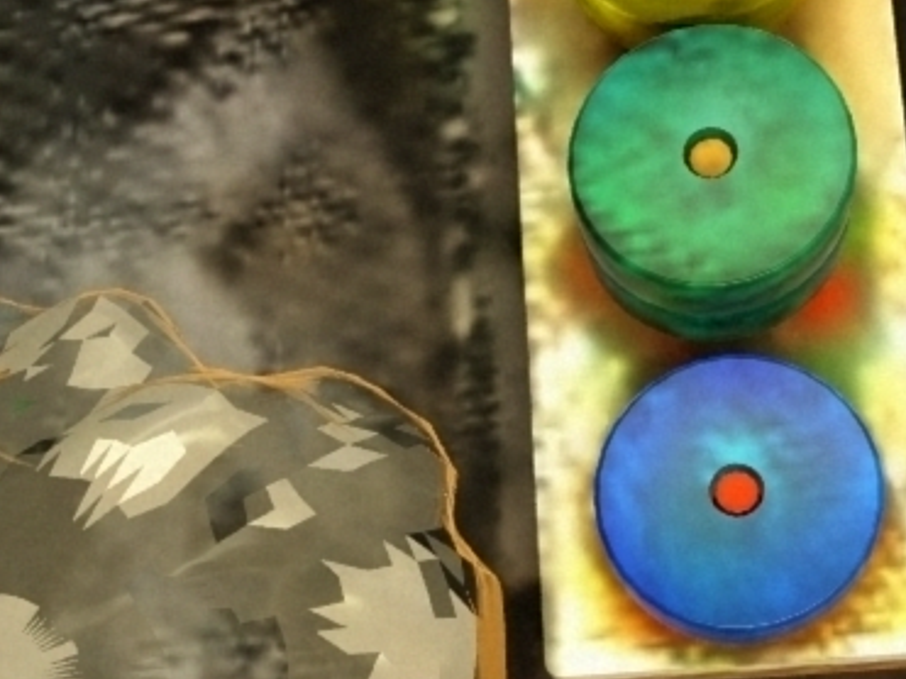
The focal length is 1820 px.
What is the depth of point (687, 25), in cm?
24.4
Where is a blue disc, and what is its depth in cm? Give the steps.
Location: (677, 533)
Edge pixels: (593, 499), (884, 499)
Span in pixels = 884 - 593 = 291 px
Real span ~ 3.6 cm
Depth = focal length * real span / span in pixels = 1820 * 3.6 / 291 = 22.5 cm
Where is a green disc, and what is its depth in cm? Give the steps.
Location: (809, 130)
Edge pixels: (711, 24), (711, 315)
Span in pixels = 315 - 24 = 291 px
Real span ~ 3.7 cm
Depth = focal length * real span / span in pixels = 1820 * 3.7 / 291 = 23.1 cm
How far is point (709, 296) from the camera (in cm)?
22.6
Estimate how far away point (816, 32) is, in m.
0.251
